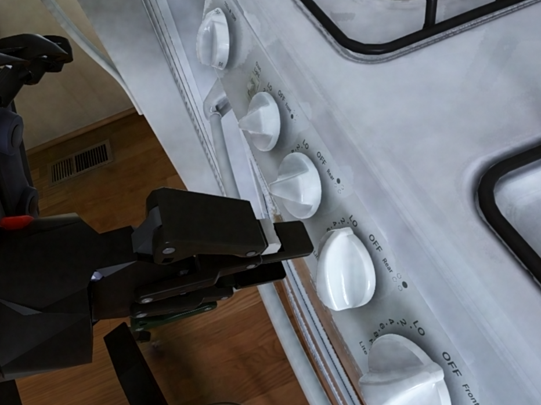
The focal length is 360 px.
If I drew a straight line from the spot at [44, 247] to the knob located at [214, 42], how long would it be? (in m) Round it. That's roughly 0.28 m.
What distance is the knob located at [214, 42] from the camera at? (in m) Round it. The camera is 0.35 m from the knob located at [214, 42].
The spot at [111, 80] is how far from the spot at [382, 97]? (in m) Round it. roughly 1.43 m
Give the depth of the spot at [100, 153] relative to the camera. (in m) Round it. The depth is 1.45 m.
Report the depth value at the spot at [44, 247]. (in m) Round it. The camera is 0.15 m from the spot at [44, 247].
